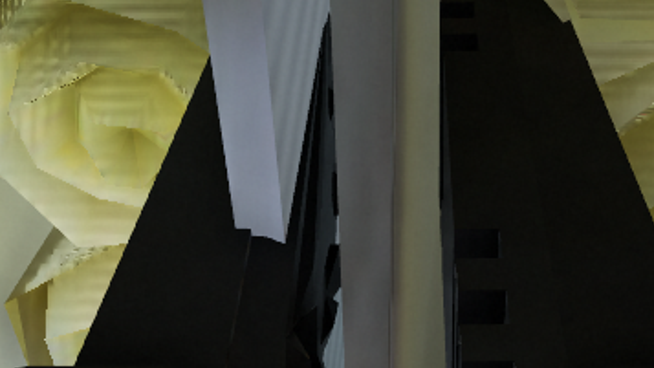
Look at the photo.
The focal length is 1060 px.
Of the point at 163,33 and the point at 510,194, which one is farther from the camera? Use a full sentence. As for the point at 510,194 and the point at 163,33, the farther away is the point at 163,33.
Of the point at 118,171 and the point at 363,162, which one is farther from the camera? Use a full sentence. As for the point at 363,162 and the point at 118,171, the farther away is the point at 118,171.
Of the point at 119,152 and the point at 570,39, which one is farther from the camera? Use a full sentence. As for the point at 570,39 and the point at 119,152, the farther away is the point at 119,152.
Compute the depth of the point at 229,173 in camera coordinates. In inches, please. Use a full sentence. The range from the camera to the point at 229,173 is 1.8 inches.
Please determine how far apart the point at 570,39 and the point at 118,171 are. In inches, please. Use a full sentence. Taking depth into account, the point at 570,39 and the point at 118,171 are 1.6 inches apart.
